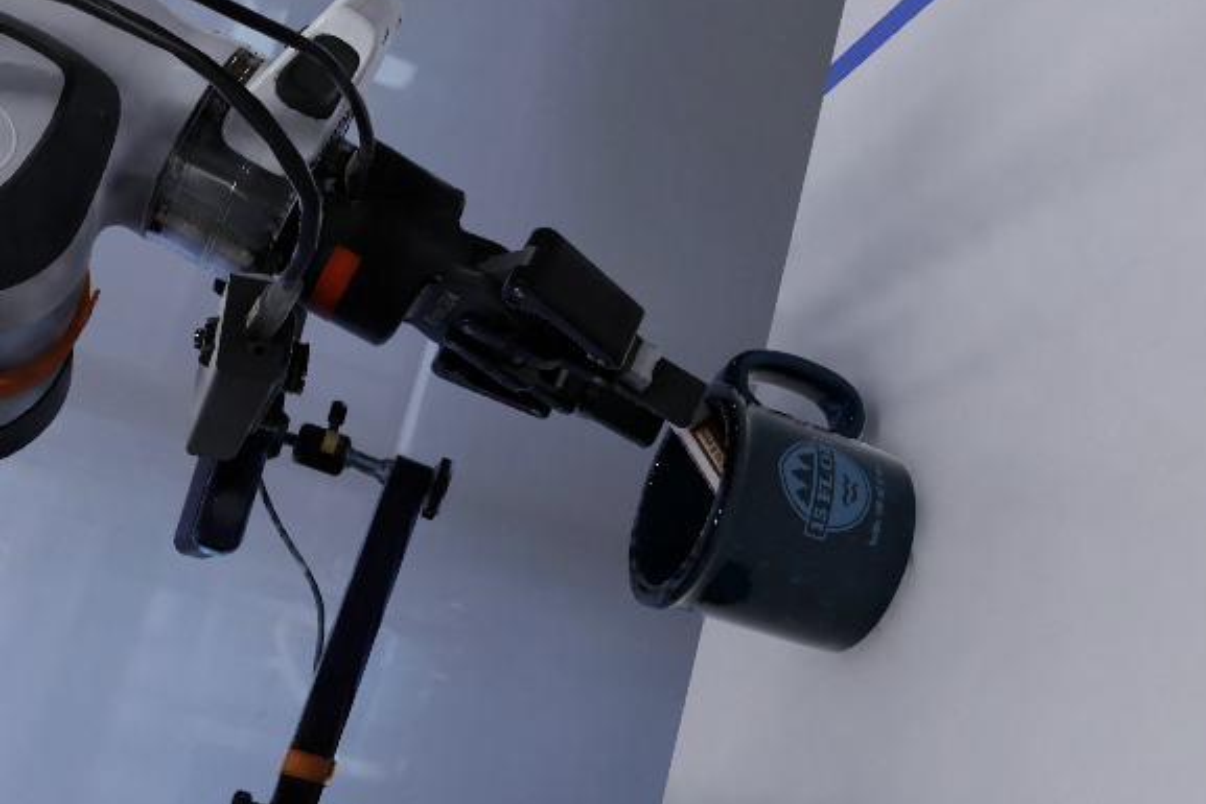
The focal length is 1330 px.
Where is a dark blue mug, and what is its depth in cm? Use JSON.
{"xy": [828, 525], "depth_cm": 54.9}
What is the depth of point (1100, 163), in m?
0.53
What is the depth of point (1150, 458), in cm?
44.2
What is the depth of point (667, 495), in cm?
62.3
